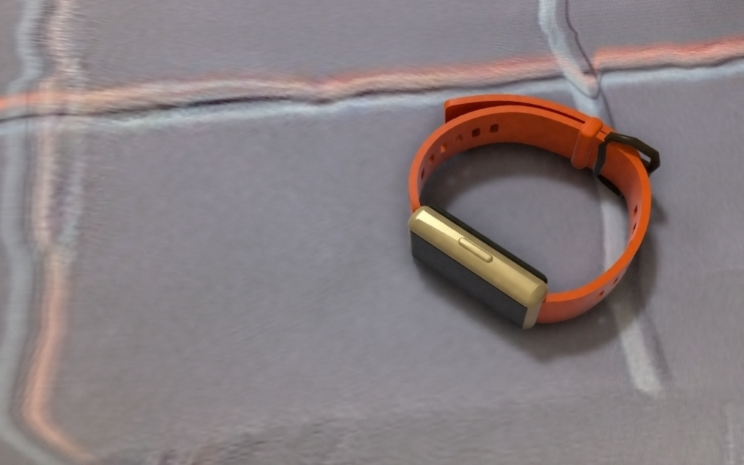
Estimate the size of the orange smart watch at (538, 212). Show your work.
Physical size ≈ 6.8 cm
Endpoints: (418, 150), (631, 260)
Apparent size = √((631 - 418)² + (260 - 150)²) = 240 px
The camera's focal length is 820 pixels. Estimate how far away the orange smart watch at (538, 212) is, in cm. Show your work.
Depth = focal length · physical size / apparent size = 820 · 6.8 / 240 = 23.2 cm
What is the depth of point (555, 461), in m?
0.219
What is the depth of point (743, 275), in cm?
23.9
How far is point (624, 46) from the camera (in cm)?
27.9
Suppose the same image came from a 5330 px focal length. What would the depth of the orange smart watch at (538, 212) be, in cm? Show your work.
Depth = focal length · physical size / apparent size = 5330 · 6.8 / 240 = 151.0 cm
